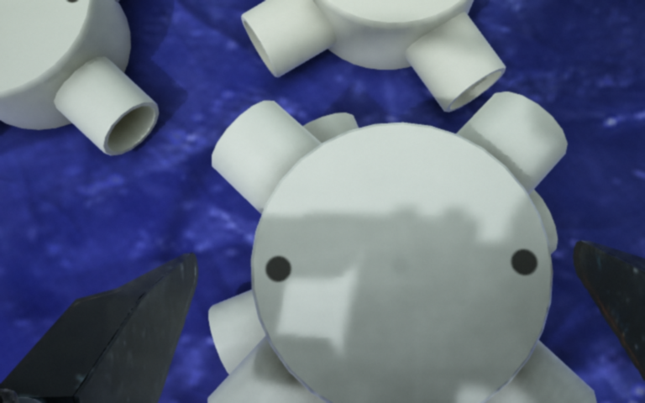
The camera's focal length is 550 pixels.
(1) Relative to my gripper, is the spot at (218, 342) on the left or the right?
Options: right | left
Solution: left
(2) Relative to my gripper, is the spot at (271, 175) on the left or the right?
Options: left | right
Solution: left
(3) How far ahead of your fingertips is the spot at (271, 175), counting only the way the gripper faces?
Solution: 0.006 m
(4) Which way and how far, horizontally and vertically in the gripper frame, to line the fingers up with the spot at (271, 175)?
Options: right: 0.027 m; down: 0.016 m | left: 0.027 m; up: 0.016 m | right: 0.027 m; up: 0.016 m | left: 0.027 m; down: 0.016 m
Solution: left: 0.027 m; up: 0.016 m
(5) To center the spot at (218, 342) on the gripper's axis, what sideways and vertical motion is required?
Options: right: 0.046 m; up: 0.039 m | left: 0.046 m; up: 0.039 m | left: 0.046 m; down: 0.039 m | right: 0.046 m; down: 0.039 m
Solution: left: 0.046 m; down: 0.039 m
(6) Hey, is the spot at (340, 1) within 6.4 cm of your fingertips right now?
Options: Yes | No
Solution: No
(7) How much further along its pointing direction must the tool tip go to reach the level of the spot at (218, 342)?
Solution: 0.016 m
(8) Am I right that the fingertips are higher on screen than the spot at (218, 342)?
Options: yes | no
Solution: yes
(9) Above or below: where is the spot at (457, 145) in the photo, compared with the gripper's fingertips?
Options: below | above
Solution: above
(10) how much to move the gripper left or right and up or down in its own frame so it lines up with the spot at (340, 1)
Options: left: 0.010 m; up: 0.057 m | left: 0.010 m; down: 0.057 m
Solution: left: 0.010 m; up: 0.057 m
